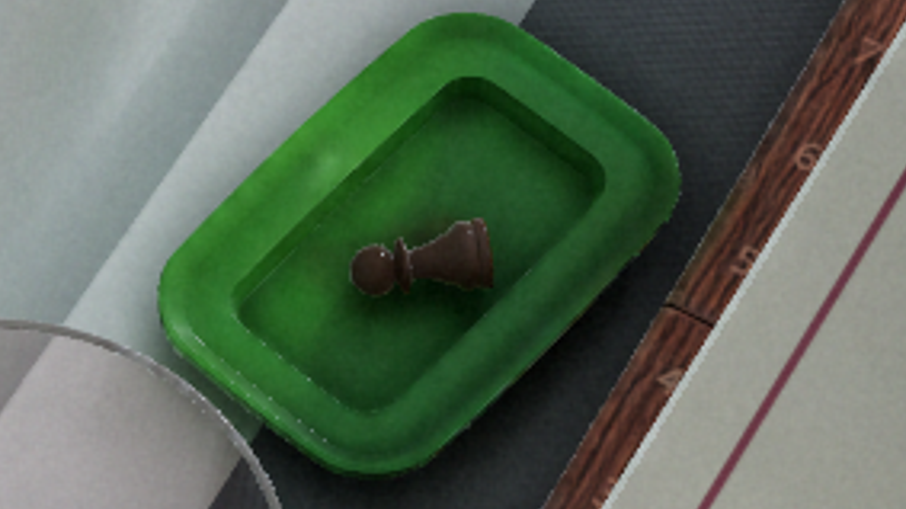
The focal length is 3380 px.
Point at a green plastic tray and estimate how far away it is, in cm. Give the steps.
Position in the image: (283, 270)
Opposite edges: (302, 125), (537, 360)
Size in pixels = sqrt((537 - 302)**2 + (360 - 125)**2) = 332 px
Physical size ~ 7.4 cm
Distance from the camera = focal length * physical size / size in pixels = 3380 * 7.4 / 332 = 75.3 cm
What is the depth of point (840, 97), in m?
0.713
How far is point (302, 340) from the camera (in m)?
0.715
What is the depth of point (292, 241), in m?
0.723
